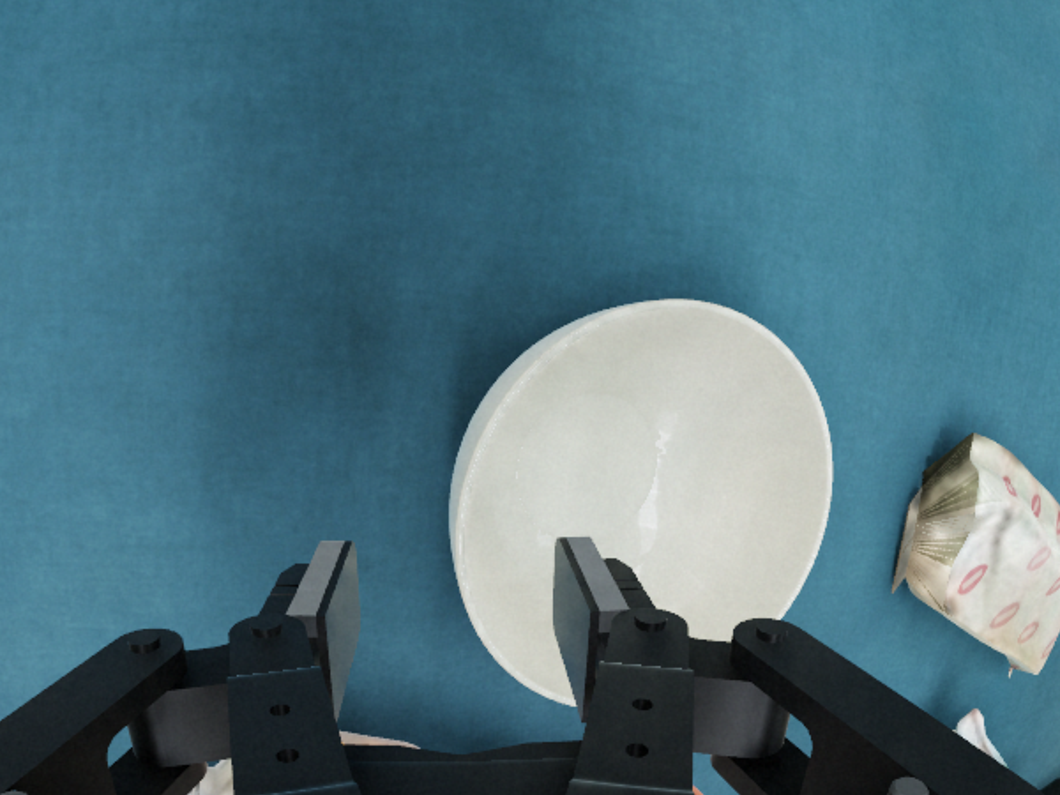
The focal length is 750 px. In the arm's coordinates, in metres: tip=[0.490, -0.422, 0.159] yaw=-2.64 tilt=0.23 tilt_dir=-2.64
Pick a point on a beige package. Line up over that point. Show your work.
Beige package: at (1013, 575)
Going straight down, the gripper lands at: (387, 473)
Gap right in the picture ~ 0.279 m
Gap up in the picture ~ -0.063 m
Picture right, in the arm's axes = (cos(yaw), sin(yaw)) = (cos(-2.64), sin(-2.64)) = (-0.877, -0.481)
Picture up, in the arm's axes = (-sin(yaw), cos(yaw)) = (0.481, -0.877)
Move = gap right * picture right + gap up * picture up = 0.279 * (-0.877, -0.481) + (-0.063) * (0.481, -0.877) = (-0.275, -0.079) m
Target = tip + move = (0.490, -0.422) + (-0.275, -0.079) = (0.215, -0.501) m
Distance to move = sqrt((-0.275)**2 + (-0.079)**2) = 0.286 m
Lined up already (within 0.02 m)? 0.286 >= 0.02, so no
